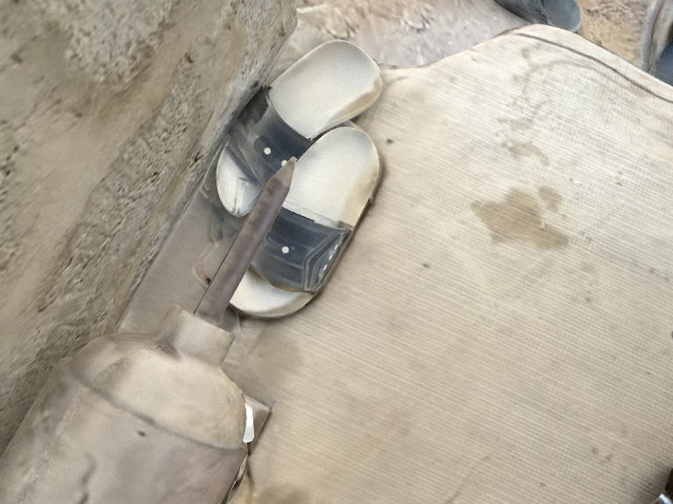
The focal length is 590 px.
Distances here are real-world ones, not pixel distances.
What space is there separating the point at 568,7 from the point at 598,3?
128 mm

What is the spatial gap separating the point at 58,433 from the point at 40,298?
0.327 ft

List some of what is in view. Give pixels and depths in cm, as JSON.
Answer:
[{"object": "bench grinder", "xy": [77, 444], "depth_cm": 38.3}, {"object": "slipper", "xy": [343, 86], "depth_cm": 66.3}]

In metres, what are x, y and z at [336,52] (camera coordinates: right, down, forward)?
(0.000, -0.224, 0.665)

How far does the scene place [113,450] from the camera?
381 mm

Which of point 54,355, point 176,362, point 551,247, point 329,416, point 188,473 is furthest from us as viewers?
point 551,247

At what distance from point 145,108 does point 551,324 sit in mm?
475

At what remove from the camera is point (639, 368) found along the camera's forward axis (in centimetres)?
65.0

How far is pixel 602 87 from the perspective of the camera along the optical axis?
2.312 feet

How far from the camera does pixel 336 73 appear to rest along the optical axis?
663 mm

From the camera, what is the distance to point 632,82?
0.717m

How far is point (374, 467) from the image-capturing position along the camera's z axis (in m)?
0.618

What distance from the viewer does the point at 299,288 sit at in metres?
0.610

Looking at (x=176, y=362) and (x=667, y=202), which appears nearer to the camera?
(x=176, y=362)

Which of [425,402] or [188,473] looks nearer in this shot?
[188,473]

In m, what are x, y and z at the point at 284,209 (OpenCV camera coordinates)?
(-0.053, -0.043, 0.595)

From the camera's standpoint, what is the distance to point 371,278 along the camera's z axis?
646 millimetres

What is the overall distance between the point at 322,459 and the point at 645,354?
372 millimetres
